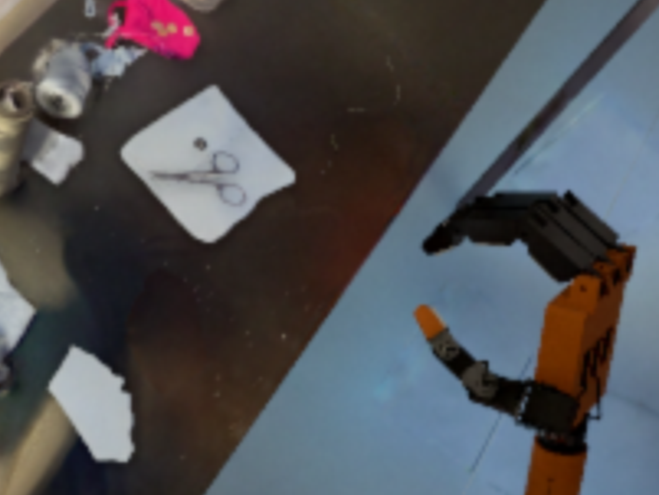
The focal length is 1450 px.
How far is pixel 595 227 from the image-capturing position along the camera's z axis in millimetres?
1346

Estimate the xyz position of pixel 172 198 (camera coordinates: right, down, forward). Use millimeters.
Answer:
(-144, -45, 1319)

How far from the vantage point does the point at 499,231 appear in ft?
4.270

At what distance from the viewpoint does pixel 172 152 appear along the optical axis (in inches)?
52.85

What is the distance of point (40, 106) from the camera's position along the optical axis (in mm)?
1313

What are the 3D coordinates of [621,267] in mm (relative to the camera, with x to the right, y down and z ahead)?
(259, 17, 1327)

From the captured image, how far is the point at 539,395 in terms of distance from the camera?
4.240 feet

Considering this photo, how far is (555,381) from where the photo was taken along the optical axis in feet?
4.304

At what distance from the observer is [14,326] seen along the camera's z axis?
1.193 m

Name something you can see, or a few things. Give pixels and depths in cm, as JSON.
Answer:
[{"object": "thread cone", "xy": [1, 119], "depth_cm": 115.3}, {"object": "pink pouch", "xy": [136, 14], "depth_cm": 140.1}, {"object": "white pouch", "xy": [195, 136], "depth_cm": 136.0}]

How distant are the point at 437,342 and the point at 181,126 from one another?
1.022 ft

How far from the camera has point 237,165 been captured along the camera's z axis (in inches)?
53.71
